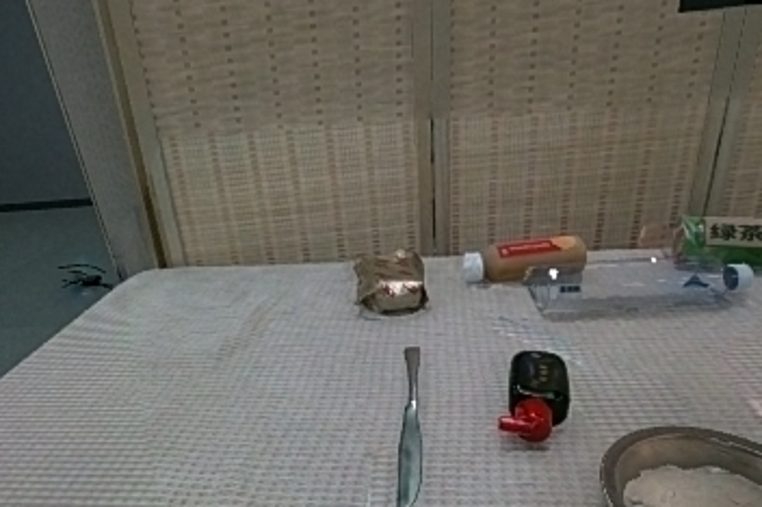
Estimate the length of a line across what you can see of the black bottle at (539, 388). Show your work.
True size ≈ 4.9 cm
Edges: (509, 388), (569, 388)
Apparent size = 569 - 509 = 60 px
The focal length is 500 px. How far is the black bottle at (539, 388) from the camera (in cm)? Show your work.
Distance = focal length * true size / apparent size = 500 * 4.9 / 60 = 40.8 cm
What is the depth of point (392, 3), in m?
0.740
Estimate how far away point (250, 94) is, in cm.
77.4
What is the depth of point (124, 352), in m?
0.617
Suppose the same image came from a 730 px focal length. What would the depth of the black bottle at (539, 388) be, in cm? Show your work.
Distance = focal length * true size / apparent size = 730 * 4.9 / 60 = 59.6 cm
